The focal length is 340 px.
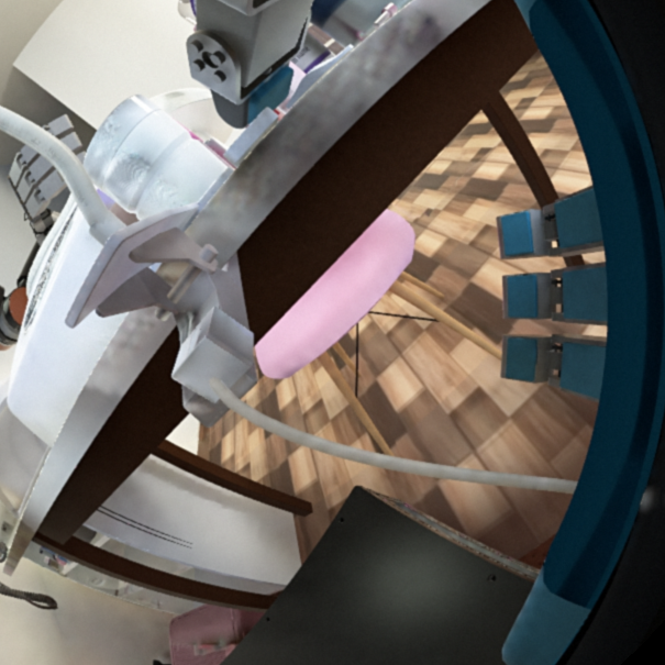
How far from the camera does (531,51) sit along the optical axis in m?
0.16

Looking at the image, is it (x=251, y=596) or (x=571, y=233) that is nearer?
(x=571, y=233)

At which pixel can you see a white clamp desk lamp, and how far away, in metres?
(217,352), 0.065 metres

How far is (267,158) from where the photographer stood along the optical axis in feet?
0.30

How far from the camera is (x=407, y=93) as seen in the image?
16.7 centimetres

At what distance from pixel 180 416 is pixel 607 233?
0.947ft

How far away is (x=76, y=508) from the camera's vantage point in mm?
309

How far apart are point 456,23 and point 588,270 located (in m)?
0.11

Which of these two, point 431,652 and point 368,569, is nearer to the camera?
point 431,652

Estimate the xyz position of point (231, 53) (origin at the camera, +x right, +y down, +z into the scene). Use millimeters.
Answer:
(-23, -68, 59)

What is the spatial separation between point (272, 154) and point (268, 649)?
618mm

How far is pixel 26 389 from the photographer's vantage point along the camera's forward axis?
0.15 meters

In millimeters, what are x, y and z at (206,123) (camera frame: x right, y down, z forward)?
(-146, -246, 322)

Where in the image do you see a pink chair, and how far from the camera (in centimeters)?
(370, 274), 68.2 centimeters

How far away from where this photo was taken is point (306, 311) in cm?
84.4

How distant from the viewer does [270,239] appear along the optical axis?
198 millimetres

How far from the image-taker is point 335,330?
665mm

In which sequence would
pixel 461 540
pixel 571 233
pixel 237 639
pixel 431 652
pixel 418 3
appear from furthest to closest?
pixel 237 639
pixel 461 540
pixel 431 652
pixel 571 233
pixel 418 3

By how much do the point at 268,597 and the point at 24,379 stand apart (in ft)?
2.49
